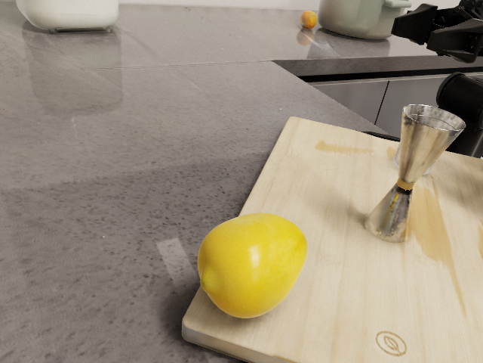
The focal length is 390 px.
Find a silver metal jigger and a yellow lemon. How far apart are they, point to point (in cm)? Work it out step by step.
Silver metal jigger: pixel (420, 135), depth ≈ 29.4 cm
Yellow lemon: pixel (250, 255), depth ≈ 23.2 cm
Difference across the image ≈ 15.1 cm
Depth difference = 29.4 - 23.2 = 6.2 cm
Total distance = √(difference across the image² + depth difference²) = √(15.1² + 6.2²) = 16.3 cm
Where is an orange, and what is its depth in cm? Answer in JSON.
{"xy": [307, 20], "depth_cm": 113.7}
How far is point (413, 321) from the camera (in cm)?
28.0
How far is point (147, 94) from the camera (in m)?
0.619
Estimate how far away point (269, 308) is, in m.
0.244
